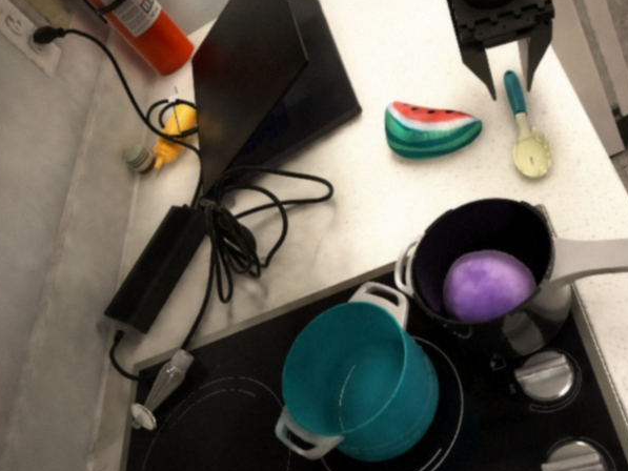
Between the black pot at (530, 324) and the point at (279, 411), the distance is 10.3 in.
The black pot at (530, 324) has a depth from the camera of 19.5 in.
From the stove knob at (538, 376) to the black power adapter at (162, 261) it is 19.3 in.
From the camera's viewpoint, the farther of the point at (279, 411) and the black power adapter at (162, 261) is the black power adapter at (162, 261).
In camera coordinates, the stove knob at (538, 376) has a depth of 19.9 in.
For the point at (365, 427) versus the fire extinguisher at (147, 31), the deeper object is the fire extinguisher at (147, 31).
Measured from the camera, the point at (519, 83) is 27.6 in away.
